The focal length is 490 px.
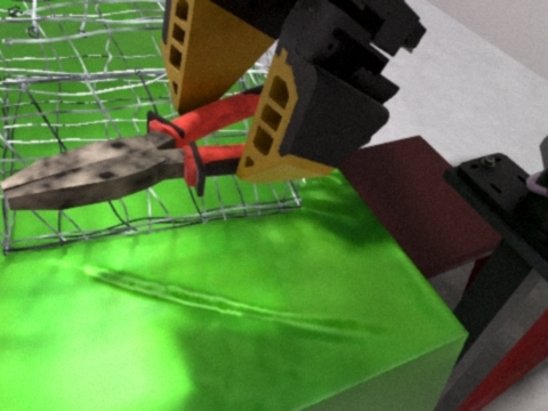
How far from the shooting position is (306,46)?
173 mm

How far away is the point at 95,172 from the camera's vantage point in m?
0.202

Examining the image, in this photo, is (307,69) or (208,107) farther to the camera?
(208,107)

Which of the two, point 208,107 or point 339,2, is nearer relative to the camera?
point 339,2

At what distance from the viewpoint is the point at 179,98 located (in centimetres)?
24.7

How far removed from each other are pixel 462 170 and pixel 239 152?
0.346m

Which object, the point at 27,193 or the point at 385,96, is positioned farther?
the point at 385,96

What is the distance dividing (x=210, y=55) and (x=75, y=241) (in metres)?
0.203

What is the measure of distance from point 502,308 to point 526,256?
3.86 inches

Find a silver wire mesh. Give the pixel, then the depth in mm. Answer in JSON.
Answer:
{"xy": [91, 77], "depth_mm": 286}

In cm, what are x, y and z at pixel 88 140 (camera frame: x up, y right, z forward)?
(6.0, -17.1, 45.8)

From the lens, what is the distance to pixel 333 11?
16.6cm

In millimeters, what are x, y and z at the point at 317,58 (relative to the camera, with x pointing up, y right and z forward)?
(53, 16, 175)

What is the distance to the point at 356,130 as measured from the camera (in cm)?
20.8

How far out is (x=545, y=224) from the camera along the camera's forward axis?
1.416 ft

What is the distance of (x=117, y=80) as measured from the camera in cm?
53.2

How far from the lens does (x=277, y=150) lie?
0.196m

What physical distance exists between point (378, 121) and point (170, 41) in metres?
0.111
